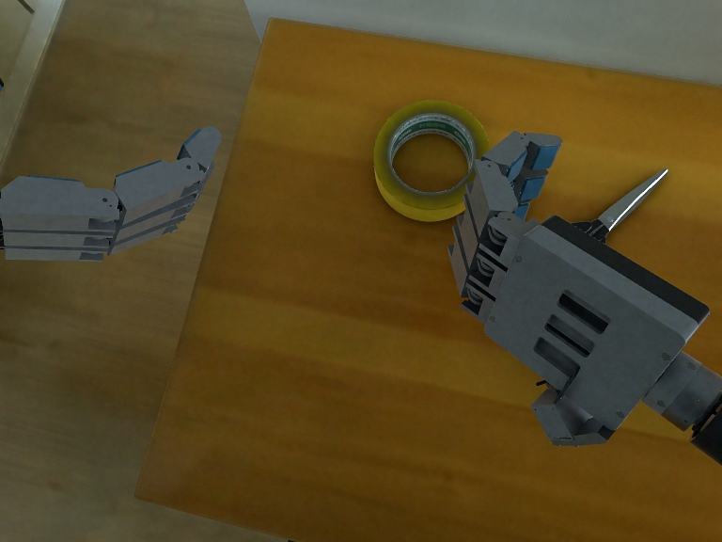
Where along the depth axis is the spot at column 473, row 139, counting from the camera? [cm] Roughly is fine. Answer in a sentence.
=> The z-distance from the camera to the spot at column 473, row 139 is 52 centimeters.
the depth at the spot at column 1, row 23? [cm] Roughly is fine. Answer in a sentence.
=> In this image, the depth of the spot at column 1, row 23 is roughly 134 centimeters.
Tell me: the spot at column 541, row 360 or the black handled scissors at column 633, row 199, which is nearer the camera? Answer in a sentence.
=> From the camera's viewpoint, the closer of the spot at column 541, row 360 and the black handled scissors at column 633, row 199 is the spot at column 541, row 360.
